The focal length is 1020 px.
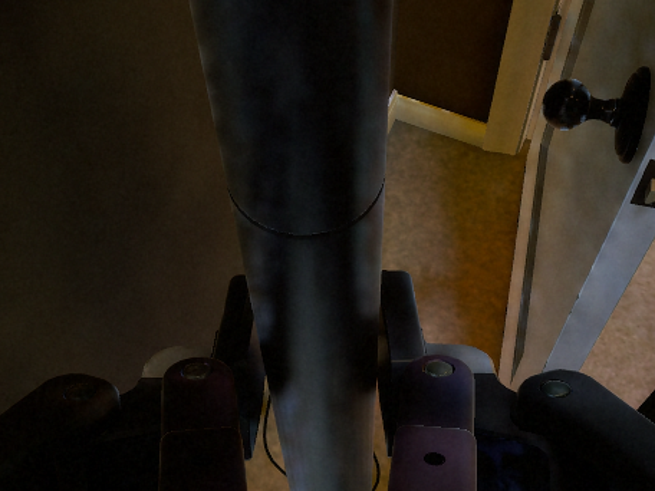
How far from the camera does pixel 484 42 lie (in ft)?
5.185

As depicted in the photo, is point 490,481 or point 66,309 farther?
point 66,309

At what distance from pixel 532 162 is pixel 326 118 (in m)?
1.566

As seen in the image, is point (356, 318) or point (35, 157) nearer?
point (356, 318)

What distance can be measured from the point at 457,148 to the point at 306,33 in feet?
5.644

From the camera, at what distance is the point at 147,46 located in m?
0.792

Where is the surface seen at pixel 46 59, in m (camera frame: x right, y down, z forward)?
(-0.181, -0.120, 0.659)

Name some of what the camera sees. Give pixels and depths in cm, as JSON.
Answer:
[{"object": "floor lamp", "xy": [287, 164], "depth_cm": 11.9}]

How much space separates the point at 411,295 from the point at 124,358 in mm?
817

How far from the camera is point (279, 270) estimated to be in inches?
5.67

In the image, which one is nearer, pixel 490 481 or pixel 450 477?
pixel 450 477

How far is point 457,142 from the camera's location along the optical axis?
180.4cm

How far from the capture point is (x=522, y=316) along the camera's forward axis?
1.403m

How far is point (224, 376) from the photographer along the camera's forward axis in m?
0.166

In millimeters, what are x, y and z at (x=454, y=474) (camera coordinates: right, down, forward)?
(17, 31, 136)

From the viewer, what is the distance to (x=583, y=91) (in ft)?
2.381

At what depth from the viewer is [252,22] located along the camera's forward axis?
99 mm

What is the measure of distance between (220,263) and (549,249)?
41.1 centimetres
